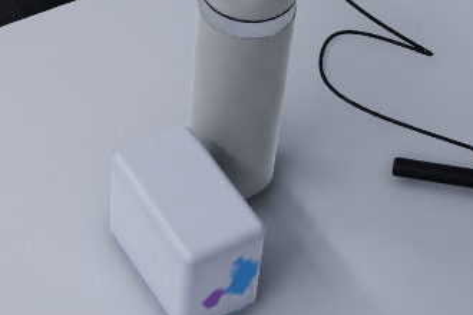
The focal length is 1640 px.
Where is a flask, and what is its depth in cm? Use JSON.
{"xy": [221, 99], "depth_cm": 115.3}
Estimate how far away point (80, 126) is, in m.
1.29
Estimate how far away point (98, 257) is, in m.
1.20
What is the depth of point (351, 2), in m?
1.38
